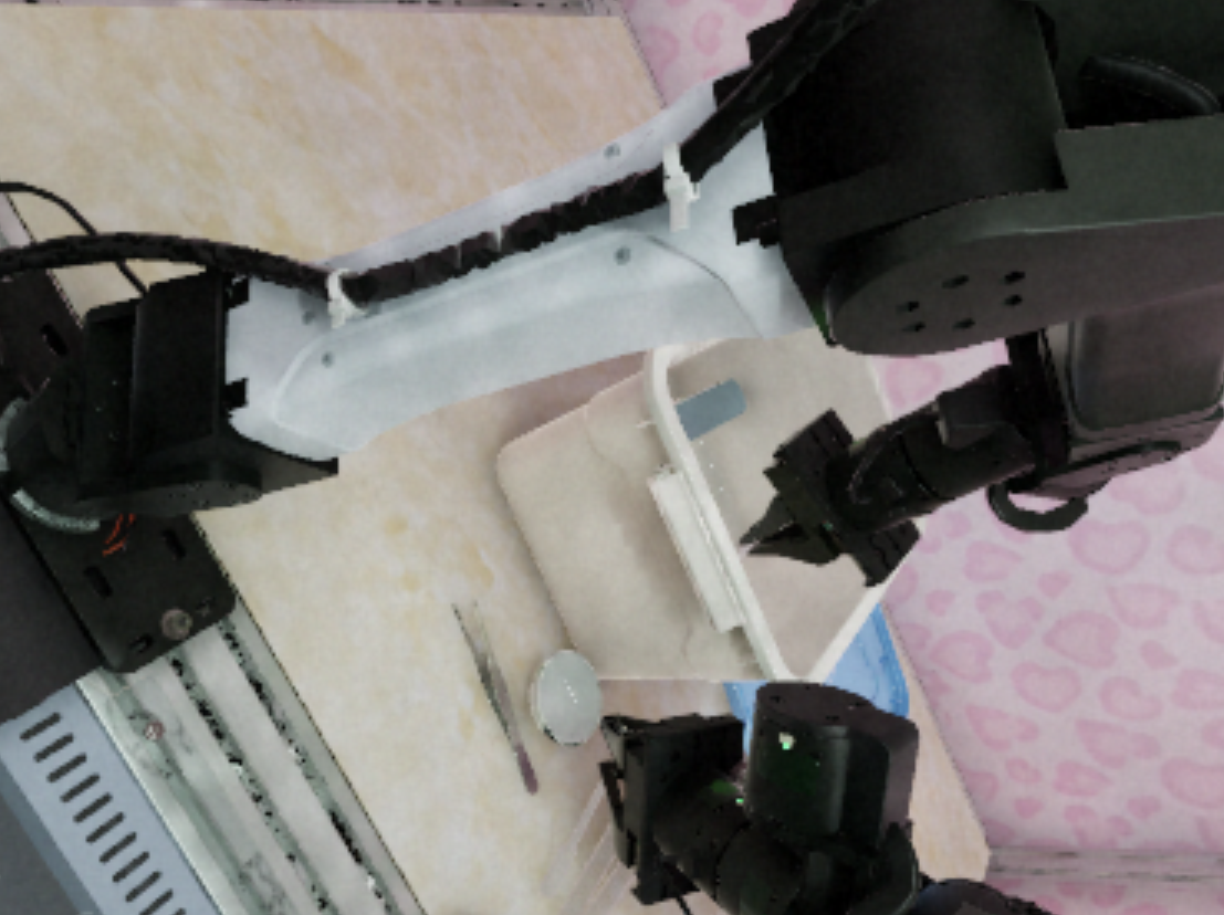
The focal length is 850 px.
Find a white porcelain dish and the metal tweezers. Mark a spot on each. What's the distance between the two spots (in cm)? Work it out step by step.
White porcelain dish: at (568, 677), depth ~ 61.1 cm
Metal tweezers: at (502, 711), depth ~ 55.7 cm
Offset in the image plane ~ 4.6 cm
Depth offset = 61.1 - 55.7 = 5.4 cm
Distance = sqrt(offset in the image plane**2 + depth offset**2) = sqrt(4.6**2 + 5.4**2) = 7.1 cm
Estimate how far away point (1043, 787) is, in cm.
105.7
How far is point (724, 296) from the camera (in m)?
0.23
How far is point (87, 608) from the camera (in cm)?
38.6
